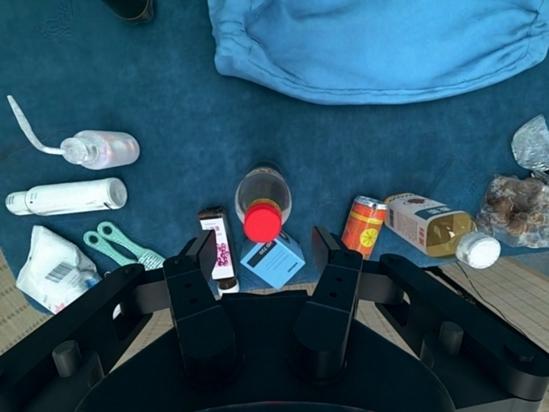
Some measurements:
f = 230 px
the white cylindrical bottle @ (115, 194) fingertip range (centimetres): 34.9
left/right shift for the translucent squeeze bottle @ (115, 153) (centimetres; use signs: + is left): 20.7
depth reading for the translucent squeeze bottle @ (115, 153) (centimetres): 32.6
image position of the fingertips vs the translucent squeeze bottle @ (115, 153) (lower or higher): lower
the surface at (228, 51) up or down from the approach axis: up
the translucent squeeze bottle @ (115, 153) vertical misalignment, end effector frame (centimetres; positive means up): 4.6
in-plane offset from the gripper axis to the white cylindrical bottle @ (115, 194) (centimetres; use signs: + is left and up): [24.5, -2.2]
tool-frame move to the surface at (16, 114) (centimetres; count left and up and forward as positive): [25.0, 8.9, 12.5]
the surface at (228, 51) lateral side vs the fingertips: left
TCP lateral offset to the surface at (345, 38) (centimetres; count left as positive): -12.1
